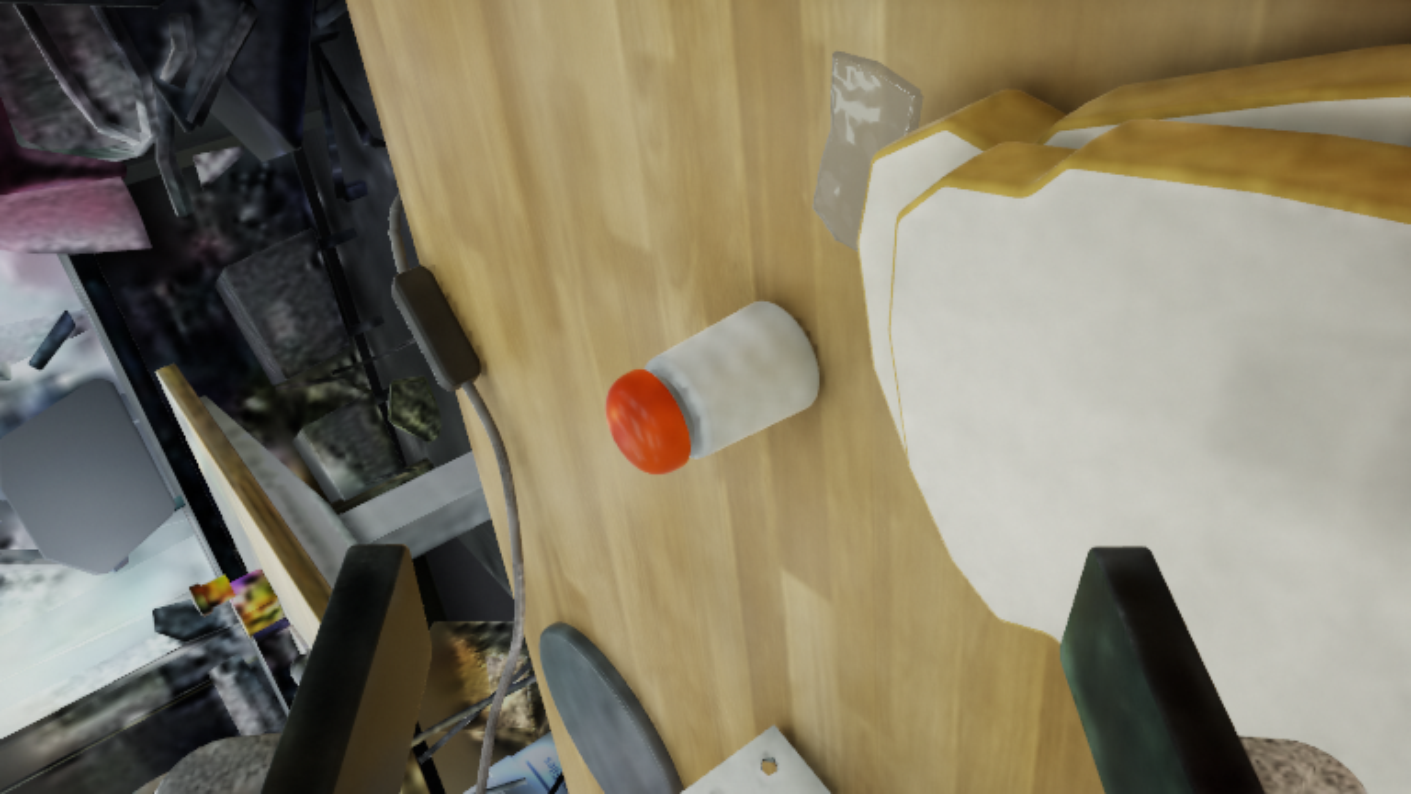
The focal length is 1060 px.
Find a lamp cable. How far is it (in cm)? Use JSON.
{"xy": [487, 423], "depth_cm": 53.9}
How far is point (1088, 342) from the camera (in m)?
0.164
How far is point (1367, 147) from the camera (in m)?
0.133
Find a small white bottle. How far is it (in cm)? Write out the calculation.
Location: (715, 381)
Edges: (712, 325), (763, 428)
Span in pixels = sqrt((763 - 712)^2 + (428 - 325)^2) = 115 px
Real span: about 3.2 cm
Distance from the camera = focal length * real span / span in pixels = 1060 * 3.2 / 115 = 29.5 cm
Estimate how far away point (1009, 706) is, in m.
0.292
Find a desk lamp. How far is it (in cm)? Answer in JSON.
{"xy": [596, 734], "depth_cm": 61.6}
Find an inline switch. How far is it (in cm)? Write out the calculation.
Location: (423, 296)
Edges: (404, 270), (464, 382)
Span in pixels = sqrt((464 - 404)^2 + (382 - 270)^2) = 127 px
Real span: about 6.5 cm
Distance from the camera = focal length * real span / span in pixels = 1060 * 6.5 / 127 = 54.3 cm
